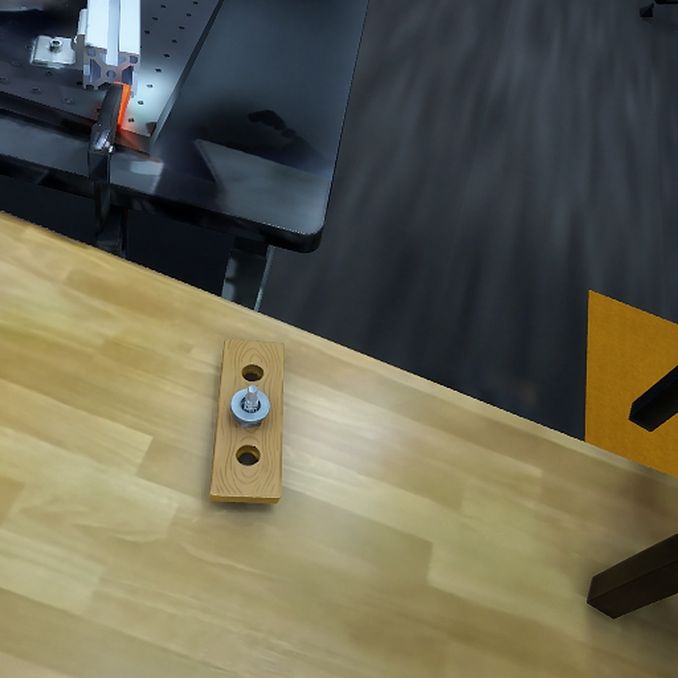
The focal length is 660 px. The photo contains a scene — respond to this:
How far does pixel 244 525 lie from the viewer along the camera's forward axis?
392 mm

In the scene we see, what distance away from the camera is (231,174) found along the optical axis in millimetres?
553

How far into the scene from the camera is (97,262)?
472mm

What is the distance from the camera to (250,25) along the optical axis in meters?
0.68

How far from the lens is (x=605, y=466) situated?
48.5 centimetres

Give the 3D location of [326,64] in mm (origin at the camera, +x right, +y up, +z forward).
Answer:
(-13, 282, 678)

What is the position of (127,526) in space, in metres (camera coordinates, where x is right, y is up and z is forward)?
(-0.120, -0.106, 0.374)

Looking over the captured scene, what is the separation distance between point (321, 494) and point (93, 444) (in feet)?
0.46

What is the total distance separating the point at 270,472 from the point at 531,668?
7.53 inches

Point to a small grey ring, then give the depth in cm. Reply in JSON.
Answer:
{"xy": [240, 416], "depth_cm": 39.4}

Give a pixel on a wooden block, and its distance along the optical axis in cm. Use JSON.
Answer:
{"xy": [240, 355], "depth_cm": 43.7}

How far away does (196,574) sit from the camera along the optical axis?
369 millimetres

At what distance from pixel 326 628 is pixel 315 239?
298 millimetres

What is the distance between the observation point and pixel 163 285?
0.47 metres

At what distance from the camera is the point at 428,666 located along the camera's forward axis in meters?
0.37

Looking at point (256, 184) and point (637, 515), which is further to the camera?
point (256, 184)

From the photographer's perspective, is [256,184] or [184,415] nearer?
[184,415]

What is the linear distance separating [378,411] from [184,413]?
132 millimetres

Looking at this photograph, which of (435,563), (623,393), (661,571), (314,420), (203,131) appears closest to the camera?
(661,571)
